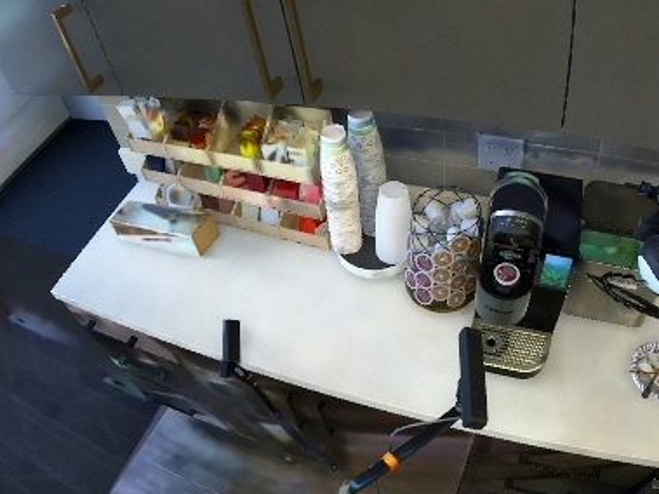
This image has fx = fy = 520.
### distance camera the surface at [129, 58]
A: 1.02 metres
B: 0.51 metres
A

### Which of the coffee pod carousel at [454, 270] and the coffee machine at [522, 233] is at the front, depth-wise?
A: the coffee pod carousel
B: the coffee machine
B

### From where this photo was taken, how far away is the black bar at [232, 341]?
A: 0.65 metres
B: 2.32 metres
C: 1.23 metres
C

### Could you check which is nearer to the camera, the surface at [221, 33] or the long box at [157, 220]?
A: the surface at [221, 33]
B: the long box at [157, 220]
A

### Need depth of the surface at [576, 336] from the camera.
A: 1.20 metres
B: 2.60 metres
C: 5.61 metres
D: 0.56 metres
A

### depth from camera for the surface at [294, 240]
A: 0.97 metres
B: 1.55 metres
B

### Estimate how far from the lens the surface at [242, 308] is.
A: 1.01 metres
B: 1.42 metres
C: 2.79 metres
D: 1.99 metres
B

